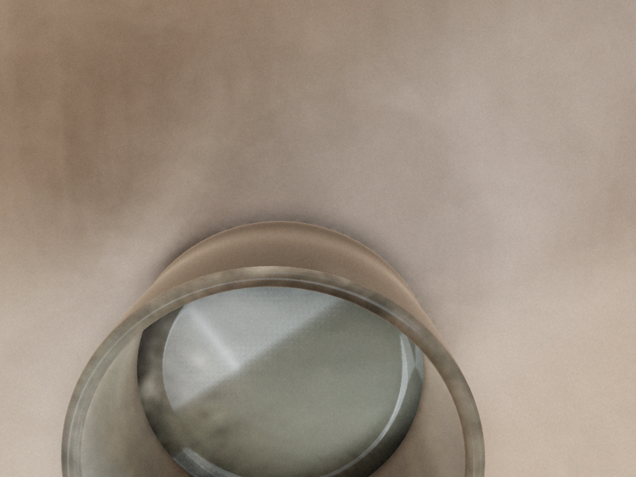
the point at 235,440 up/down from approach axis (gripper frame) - Down 1 inch
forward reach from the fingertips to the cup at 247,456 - 2 inches
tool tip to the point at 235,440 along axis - 2 inches
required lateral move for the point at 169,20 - Left
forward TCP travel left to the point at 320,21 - 2 inches
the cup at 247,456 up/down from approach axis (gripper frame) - Down 1 inch
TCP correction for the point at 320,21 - Right 0 inches; up 2 inches
